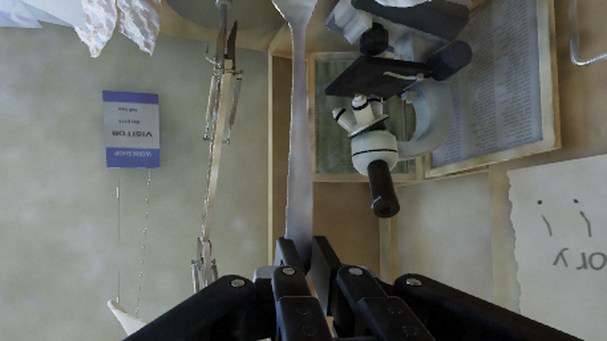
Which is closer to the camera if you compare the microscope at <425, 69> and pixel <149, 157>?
Going with the microscope at <425, 69>.
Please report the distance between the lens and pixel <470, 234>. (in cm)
Its depth is about 55.7 cm.
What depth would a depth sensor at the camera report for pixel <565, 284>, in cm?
Close to 41.2 cm.
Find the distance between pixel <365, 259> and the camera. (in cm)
Its depth is about 65.0 cm.
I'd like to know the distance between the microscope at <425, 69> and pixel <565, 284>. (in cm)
Looks like 28.4 cm.
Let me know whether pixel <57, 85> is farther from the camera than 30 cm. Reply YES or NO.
YES.
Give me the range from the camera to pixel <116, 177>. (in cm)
56.5 cm or so.
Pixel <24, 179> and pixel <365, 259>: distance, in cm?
They're about 61.4 cm apart.
